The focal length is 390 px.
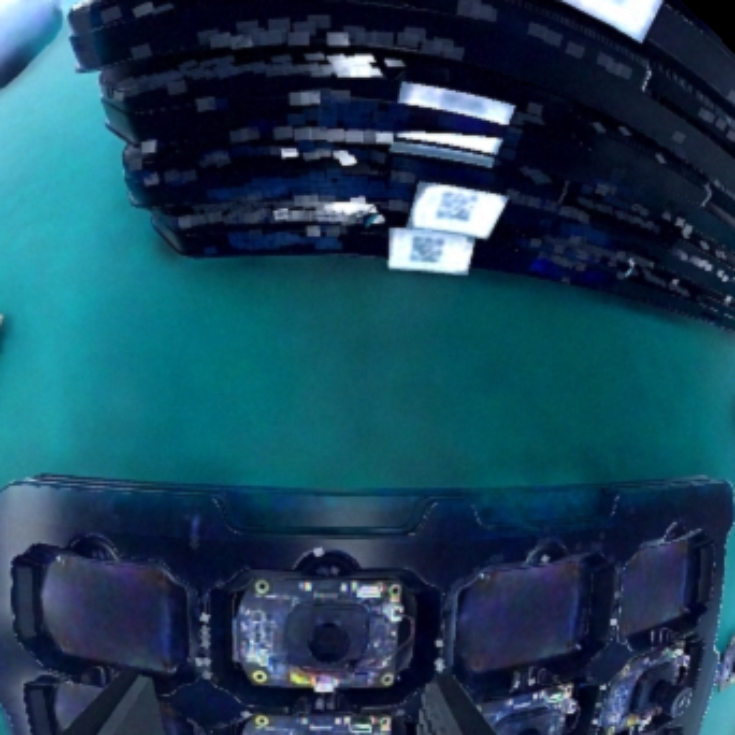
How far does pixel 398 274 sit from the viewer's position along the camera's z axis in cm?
16.5

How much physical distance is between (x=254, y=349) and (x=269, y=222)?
0.167 feet

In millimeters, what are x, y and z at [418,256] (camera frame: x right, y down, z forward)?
(22, -47, 161)

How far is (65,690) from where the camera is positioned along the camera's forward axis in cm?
7.7

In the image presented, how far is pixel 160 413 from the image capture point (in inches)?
5.07

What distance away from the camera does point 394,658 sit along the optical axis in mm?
103

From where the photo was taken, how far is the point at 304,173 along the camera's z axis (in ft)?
0.402

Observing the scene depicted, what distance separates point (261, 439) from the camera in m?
0.131

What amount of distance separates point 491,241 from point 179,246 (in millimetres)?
133

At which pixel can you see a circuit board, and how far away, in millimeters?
(635, 697), 103 millimeters

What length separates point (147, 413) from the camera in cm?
12.8

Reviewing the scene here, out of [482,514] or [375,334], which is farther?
[375,334]

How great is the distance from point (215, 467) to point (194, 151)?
0.114 m

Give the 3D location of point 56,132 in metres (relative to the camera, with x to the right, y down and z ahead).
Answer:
(-0.207, -0.184, 0.184)

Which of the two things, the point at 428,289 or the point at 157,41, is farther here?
the point at 428,289

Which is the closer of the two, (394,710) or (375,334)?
(394,710)

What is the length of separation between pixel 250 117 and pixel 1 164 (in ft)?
0.828

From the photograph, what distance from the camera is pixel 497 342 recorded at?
16.0 centimetres
